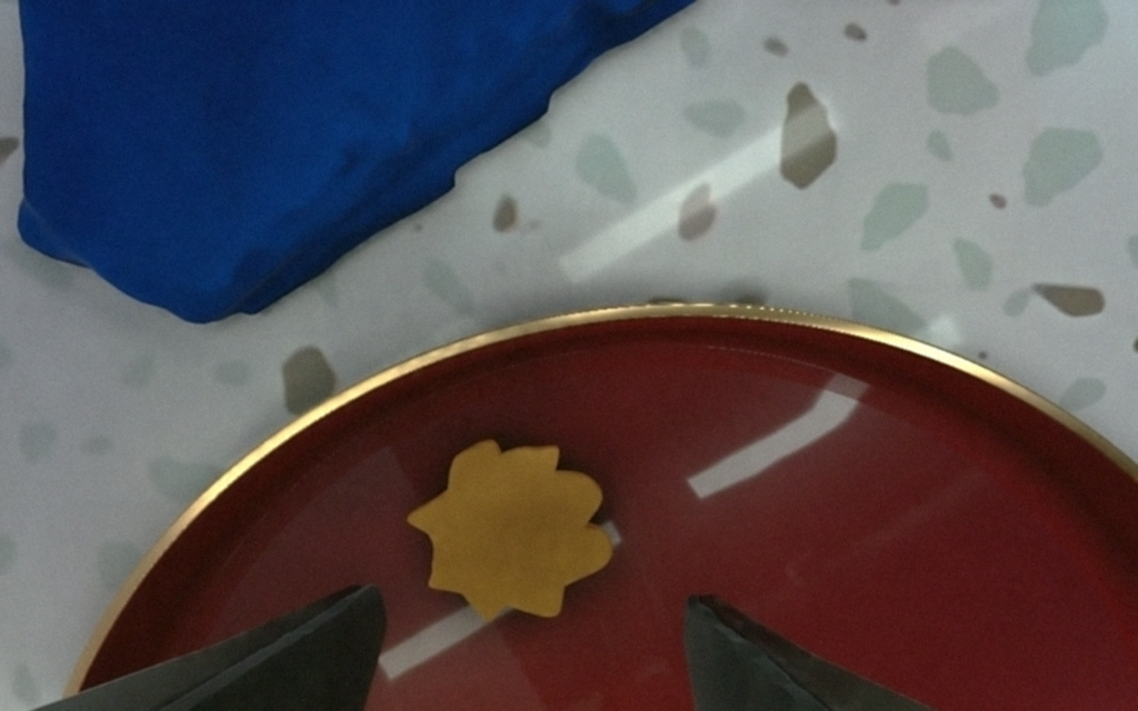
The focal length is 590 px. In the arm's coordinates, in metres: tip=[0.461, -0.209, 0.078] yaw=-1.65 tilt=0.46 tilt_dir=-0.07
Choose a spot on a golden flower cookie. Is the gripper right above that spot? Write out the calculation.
Golden flower cookie: pixel (478, 526)
Where the gripper would land: (537, 526)
Gap right in the picture: about -0.013 m
Gap up in the picture: about 0.000 m
Picture right, in the arm's axes = (cos(yaw), sin(yaw)) = (cos(-1.65), sin(-1.65)) = (-0.079, -0.997)
Picture up, in the arm's axes = (-sin(yaw), cos(yaw)) = (0.997, -0.079)
Move = gap right * picture right + gap up * picture up = -0.013 * (-0.079, -0.997) + 0.000 * (0.997, -0.079) = (0.001, 0.013) m
Goal = tip + move = (0.461, -0.209) + (0.001, 0.013) = (0.462, -0.196) m
Length of the move = sqrt(0.001^2 + 0.013^2) = 0.013 m
Lined up (within 0.02 m)? 0.013 < 0.02, so yes
